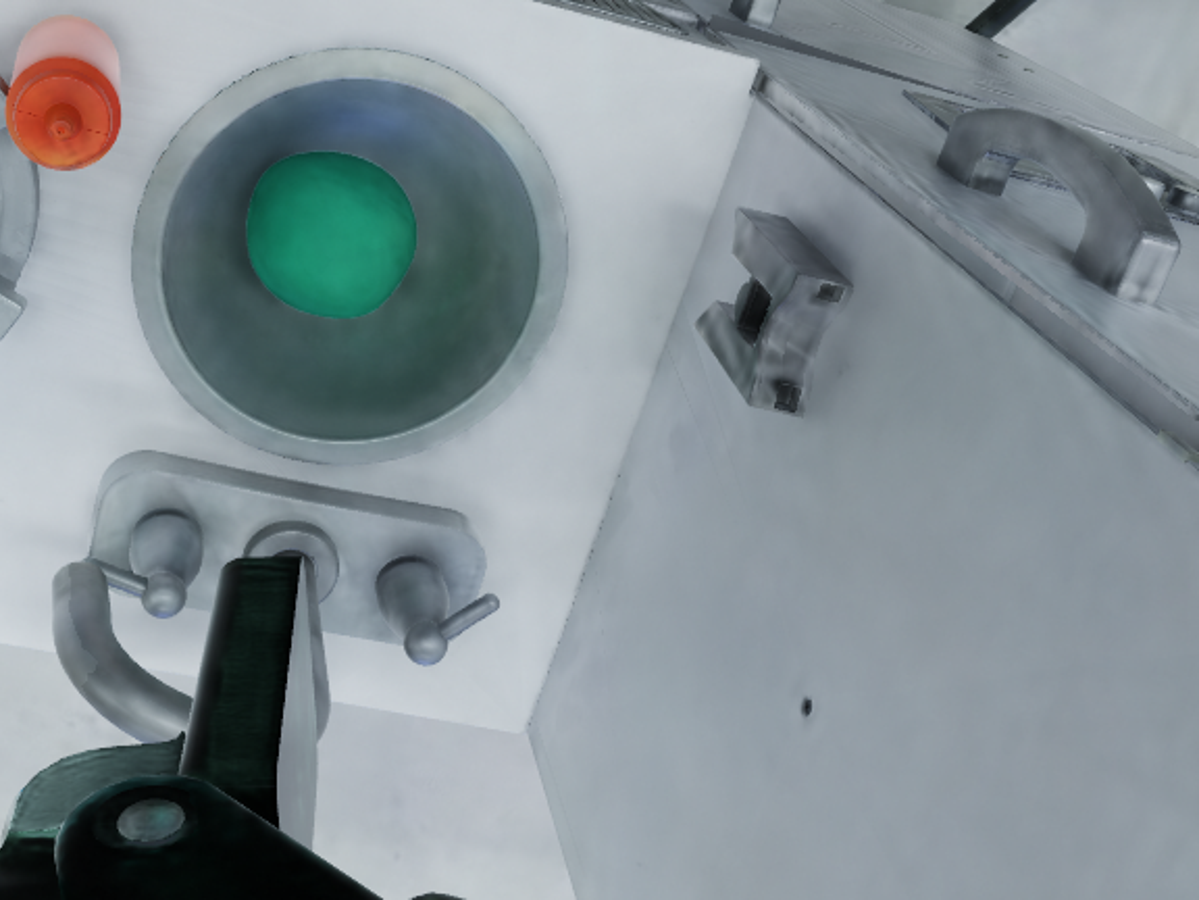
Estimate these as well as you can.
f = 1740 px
narrower than 3.5 cm, the green ball located at (346, 240)?
=> no
